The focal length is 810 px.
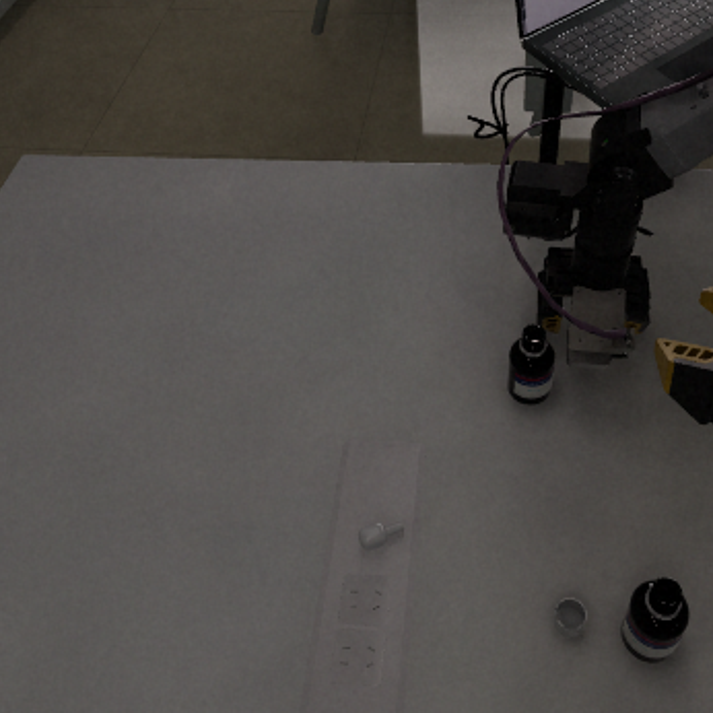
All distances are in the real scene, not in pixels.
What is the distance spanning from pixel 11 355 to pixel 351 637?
518 mm

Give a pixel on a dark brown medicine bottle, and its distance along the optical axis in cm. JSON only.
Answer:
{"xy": [656, 629], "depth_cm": 65.2}

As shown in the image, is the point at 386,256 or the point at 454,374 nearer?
the point at 454,374

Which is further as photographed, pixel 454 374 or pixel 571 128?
pixel 571 128

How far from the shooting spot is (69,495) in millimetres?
864

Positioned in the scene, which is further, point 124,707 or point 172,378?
point 172,378

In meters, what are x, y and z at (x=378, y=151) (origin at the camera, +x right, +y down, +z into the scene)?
(0.066, -0.595, 2.265)

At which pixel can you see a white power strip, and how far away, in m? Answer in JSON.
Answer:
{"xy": [357, 602], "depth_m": 0.762}

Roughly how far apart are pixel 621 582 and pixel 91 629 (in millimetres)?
473

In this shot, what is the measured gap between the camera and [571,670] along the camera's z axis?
707 mm

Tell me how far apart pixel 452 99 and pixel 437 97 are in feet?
0.15

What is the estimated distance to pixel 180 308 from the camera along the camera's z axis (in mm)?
998

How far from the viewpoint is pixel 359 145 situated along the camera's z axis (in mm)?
2290

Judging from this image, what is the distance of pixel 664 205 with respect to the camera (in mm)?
1017

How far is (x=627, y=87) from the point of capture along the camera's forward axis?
969 millimetres

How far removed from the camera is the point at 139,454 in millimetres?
883

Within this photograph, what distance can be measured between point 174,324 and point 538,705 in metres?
0.57

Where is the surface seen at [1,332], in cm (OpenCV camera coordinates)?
(-41.1, -3.7, 100.5)

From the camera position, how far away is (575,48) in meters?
1.01
